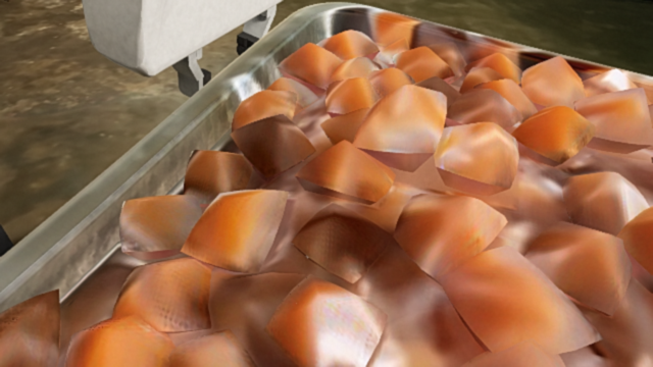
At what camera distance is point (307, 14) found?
22.6cm

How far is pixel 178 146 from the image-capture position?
157 mm

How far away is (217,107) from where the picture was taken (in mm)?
172

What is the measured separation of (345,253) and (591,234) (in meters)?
0.06

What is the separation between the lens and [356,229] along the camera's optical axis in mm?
109

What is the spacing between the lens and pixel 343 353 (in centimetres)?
8.8

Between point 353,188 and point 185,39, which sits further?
point 185,39

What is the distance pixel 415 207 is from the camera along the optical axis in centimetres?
11.2

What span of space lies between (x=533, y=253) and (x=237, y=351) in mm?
74

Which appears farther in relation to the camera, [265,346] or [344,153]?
[344,153]

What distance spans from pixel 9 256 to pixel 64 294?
0.02m

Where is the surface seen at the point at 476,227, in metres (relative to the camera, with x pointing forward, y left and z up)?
(0.102, -0.035, -0.010)

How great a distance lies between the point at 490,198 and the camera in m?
0.13

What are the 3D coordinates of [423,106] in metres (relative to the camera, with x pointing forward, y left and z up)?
(0.122, -0.027, 0.021)

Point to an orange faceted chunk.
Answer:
[331,317]

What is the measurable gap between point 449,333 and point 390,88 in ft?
0.34

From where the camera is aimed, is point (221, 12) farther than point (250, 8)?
No

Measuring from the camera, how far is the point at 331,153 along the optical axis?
12.5 cm
